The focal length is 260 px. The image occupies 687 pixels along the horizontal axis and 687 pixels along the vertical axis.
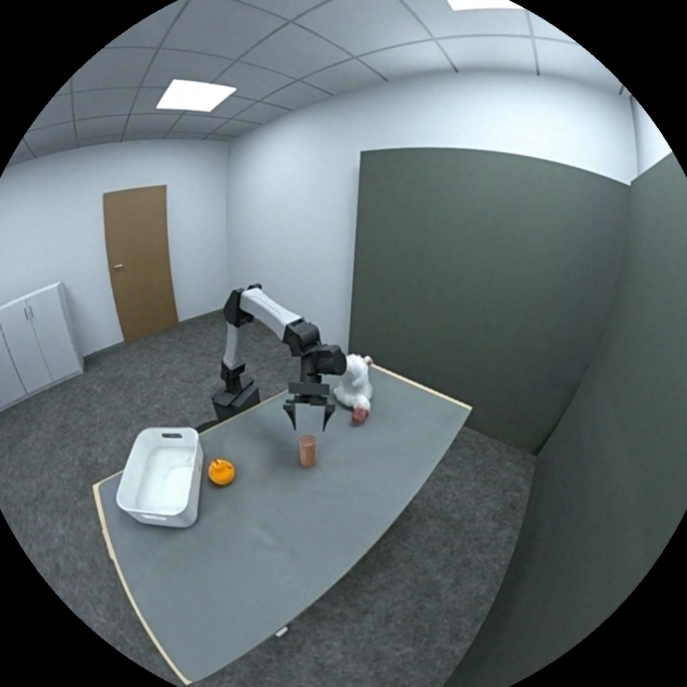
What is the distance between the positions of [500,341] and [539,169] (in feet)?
3.76

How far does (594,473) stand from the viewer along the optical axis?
23.74 inches

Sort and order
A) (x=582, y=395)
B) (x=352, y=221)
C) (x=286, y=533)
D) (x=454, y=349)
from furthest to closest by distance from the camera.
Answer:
1. (x=352, y=221)
2. (x=454, y=349)
3. (x=582, y=395)
4. (x=286, y=533)

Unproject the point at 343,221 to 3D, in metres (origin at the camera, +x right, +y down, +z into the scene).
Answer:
(0.003, -1.082, 2.166)

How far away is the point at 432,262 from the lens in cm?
167.8

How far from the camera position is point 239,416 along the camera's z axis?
84.9 cm

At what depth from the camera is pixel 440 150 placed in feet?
4.36

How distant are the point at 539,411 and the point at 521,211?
4.393 feet

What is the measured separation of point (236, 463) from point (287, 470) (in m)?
0.15

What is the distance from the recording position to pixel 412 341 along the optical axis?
6.515 feet

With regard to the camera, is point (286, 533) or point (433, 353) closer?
point (286, 533)

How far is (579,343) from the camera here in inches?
46.06

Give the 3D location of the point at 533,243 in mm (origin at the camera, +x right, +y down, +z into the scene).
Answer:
(1132, -597, 1198)

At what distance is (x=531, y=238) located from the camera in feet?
3.94

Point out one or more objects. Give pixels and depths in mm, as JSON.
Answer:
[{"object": "orange pear", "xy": [219, 468], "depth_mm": 561}, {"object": "white plastic basket", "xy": [162, 464], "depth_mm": 602}, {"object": "brown wooden cylinder", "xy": [306, 455], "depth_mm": 658}]

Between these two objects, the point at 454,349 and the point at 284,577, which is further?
the point at 454,349

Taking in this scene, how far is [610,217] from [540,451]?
168.2 cm

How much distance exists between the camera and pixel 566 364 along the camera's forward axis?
1.26m
